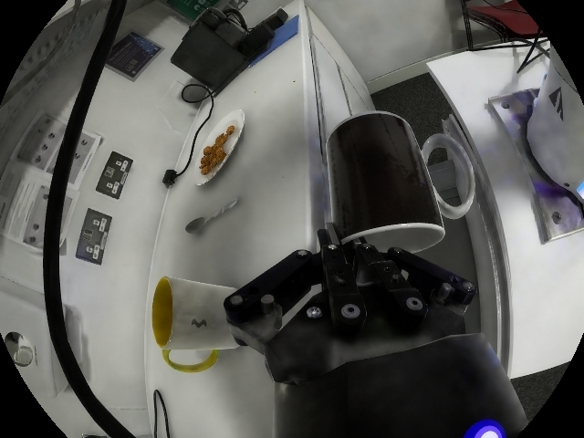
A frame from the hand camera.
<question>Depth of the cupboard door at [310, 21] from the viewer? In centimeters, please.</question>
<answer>Approx. 63.2 cm</answer>
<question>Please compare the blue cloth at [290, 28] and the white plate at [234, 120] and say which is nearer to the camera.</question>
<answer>The white plate</answer>
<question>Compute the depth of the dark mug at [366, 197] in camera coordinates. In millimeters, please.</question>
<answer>Approx. 129 mm</answer>
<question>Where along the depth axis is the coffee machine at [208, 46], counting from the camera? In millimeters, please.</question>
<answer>Approx. 499 mm</answer>
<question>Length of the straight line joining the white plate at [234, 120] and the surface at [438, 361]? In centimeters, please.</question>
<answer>Approx. 50.1 cm</answer>
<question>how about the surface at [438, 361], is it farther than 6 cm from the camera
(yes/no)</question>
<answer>No</answer>
